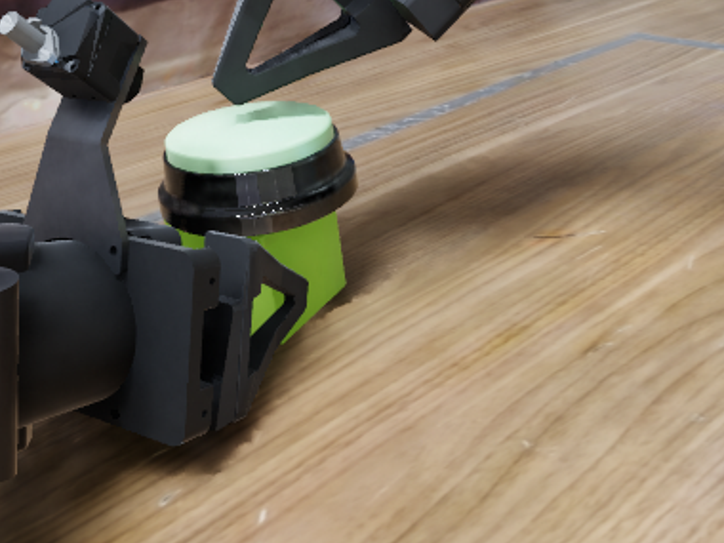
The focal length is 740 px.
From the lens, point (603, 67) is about 25.3 inches away.
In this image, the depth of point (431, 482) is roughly 9.8 inches.
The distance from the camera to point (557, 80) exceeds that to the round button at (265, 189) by 12.9 inches.
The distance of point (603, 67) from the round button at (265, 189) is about 17.7 inches.
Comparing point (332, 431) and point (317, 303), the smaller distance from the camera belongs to point (332, 431).
